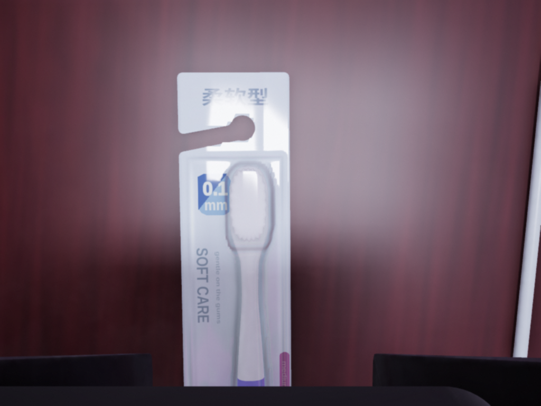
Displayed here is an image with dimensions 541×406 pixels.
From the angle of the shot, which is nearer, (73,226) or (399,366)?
(399,366)

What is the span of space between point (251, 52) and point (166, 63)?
0.102ft

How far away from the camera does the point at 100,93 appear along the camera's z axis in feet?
0.602

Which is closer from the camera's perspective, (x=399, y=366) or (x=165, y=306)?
(x=399, y=366)

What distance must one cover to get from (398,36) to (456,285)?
9.5 cm

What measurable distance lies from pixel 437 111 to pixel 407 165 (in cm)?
2.3

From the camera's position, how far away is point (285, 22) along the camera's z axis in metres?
0.184

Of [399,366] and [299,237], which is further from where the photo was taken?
[299,237]

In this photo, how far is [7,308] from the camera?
0.188 metres

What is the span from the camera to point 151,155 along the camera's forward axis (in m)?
0.186

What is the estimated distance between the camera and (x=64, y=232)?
0.612 ft

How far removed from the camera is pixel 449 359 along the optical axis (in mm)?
73

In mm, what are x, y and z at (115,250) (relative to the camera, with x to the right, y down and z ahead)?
(-57, 17, 188)

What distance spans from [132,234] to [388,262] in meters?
0.096

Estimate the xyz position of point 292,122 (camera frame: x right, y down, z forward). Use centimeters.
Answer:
(0.8, -2.9, 18.7)

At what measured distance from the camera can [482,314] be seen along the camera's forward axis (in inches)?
7.65

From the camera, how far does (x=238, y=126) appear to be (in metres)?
0.186
